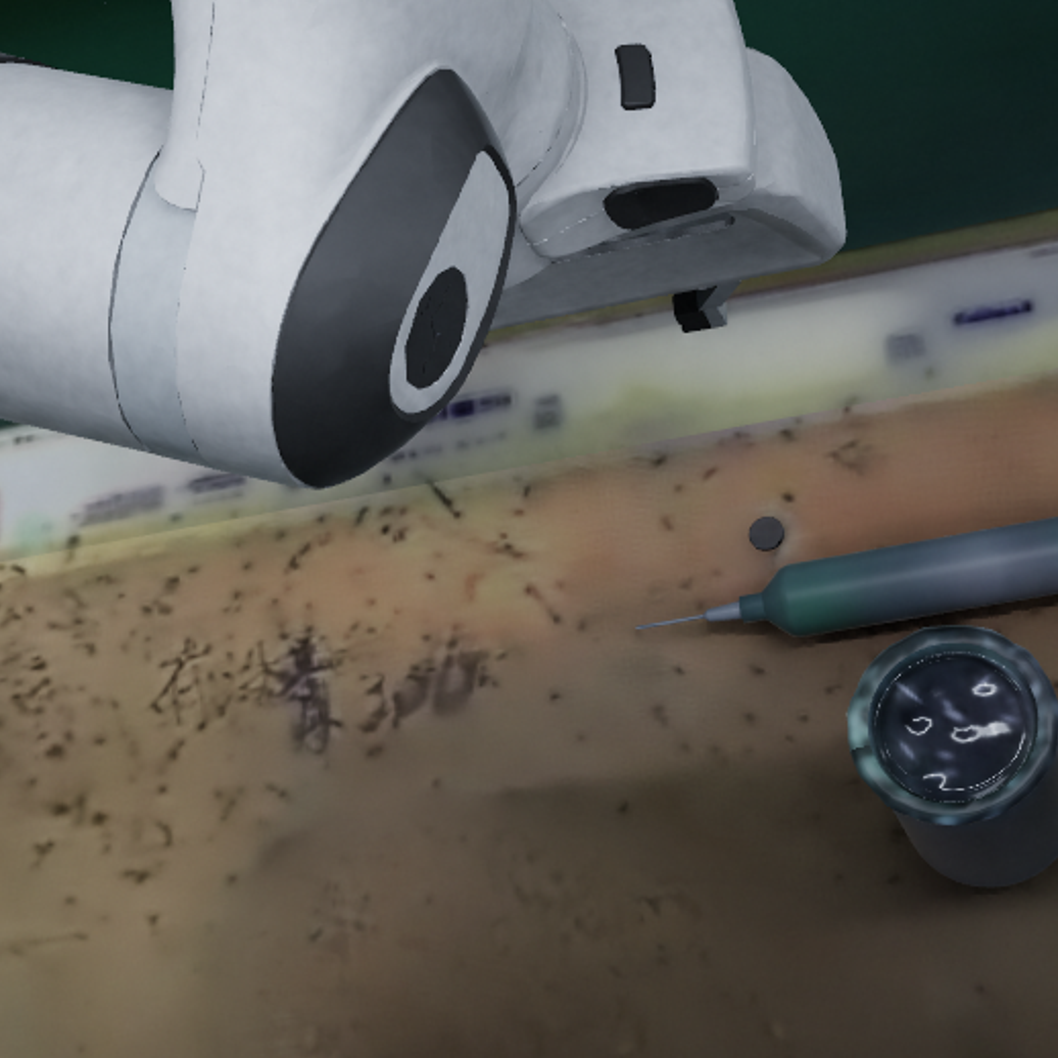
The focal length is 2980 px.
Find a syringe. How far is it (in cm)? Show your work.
Position in the image: (905, 589)
Opposite edges: (858, 551), (871, 624)
Span in pixels = sqrt((871 - 858)^2 + (624 - 551)^2) = 74 px
Physical span: about 2.6 cm
Distance from the camera = focal length * physical span / span in pixels = 2980 * 2.6 / 74 = 104.7 cm
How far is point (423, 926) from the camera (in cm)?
107.8
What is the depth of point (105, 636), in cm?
116.6
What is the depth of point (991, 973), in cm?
100.4
